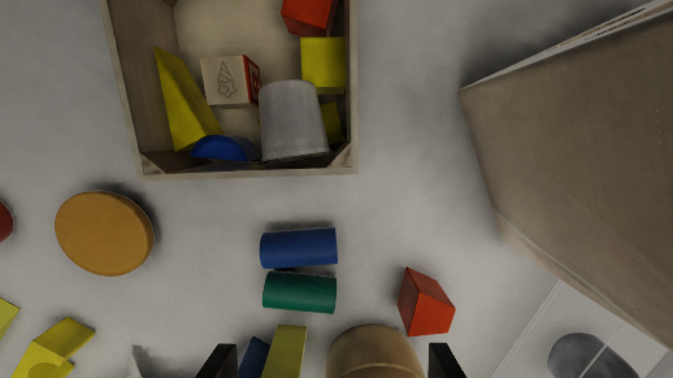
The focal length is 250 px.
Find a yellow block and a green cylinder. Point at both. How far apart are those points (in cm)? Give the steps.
Yellow block: at (292, 339), depth ≈ 23.0 cm
Green cylinder: at (324, 295), depth ≈ 21.0 cm
Difference in the image plane ≈ 5.6 cm
Depth difference = 23.0 − 21.0 = 2.0 cm
Total distance = √(difference in the image plane² + depth difference²) = √(5.6² + 2.0²) = 5.9 cm
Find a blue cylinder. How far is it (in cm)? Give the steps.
Pixel: (272, 248)
Edges: (260, 250), (337, 245)
Size in the image = √((337 − 260)² + (250 − 245)²) = 77 px
Physical size ≈ 6.1 cm
Distance from the camera = focal length × physical size ÷ size in the image = 250 × 6.1 ÷ 77 = 19.8 cm
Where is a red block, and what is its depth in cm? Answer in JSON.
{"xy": [302, 5], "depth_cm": 15.6}
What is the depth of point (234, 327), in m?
0.249
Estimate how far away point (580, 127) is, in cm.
11.1
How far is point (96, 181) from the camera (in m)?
0.214
